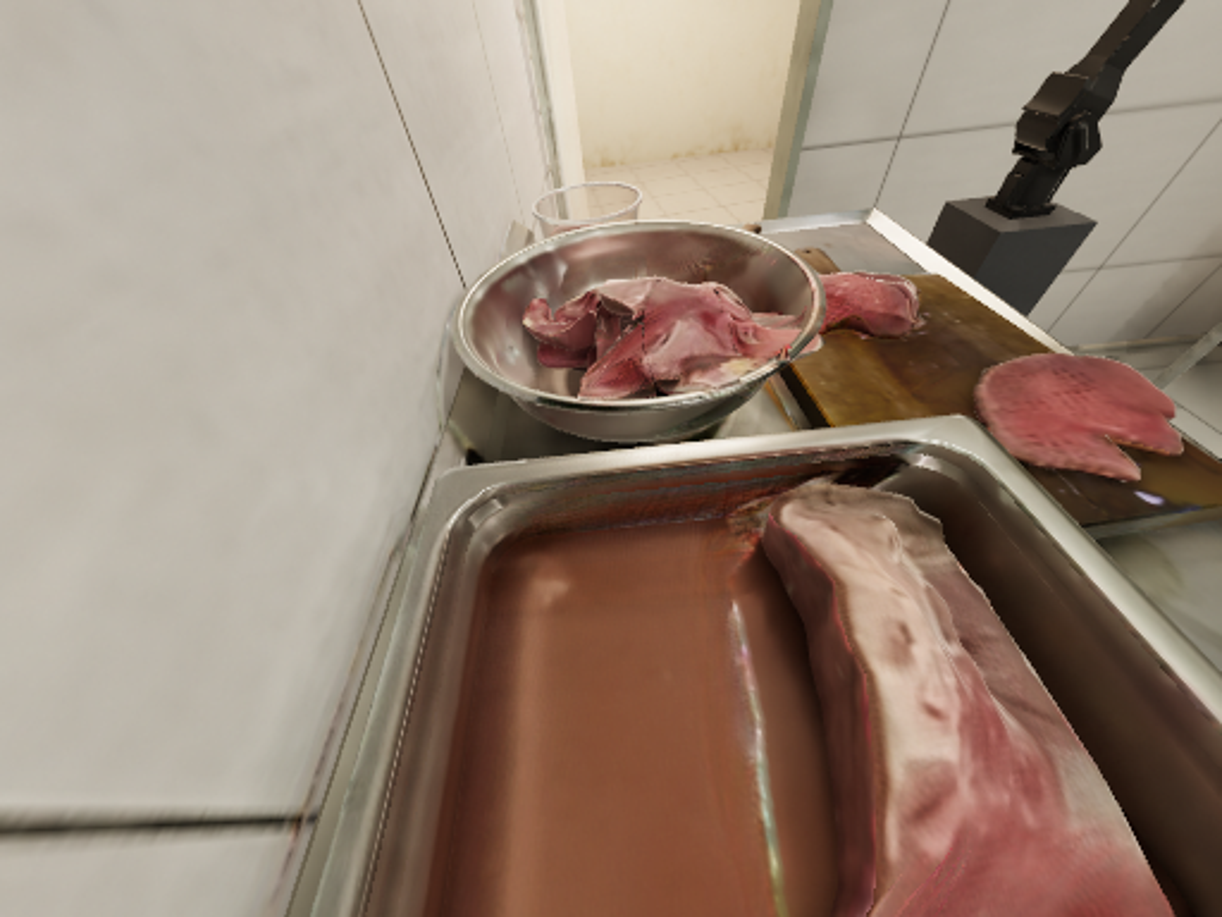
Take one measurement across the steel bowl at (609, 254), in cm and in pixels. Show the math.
Physical size ≈ 30.3 cm
Edges: (451, 330), (818, 330)
Size in pixels = 818 − 451 = 367 px
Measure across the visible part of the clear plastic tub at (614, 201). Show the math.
Physical size ≈ 15.0 cm
Edges: (534, 216), (641, 194)
Size in pixels = √((641 − 534)² + (216 − 194)²) = 109 px
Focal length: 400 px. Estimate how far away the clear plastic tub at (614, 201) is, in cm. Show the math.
Distance from the camera = focal length × physical size / size in pixels = 400 × 15.0 / 109 = 55.0 cm
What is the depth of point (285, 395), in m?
0.19
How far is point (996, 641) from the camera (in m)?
0.19
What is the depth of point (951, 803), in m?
0.14
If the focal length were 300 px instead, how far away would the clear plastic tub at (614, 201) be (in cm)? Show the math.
Distance from the camera = focal length × physical size / size in pixels = 300 × 15.0 / 109 = 41.3 cm
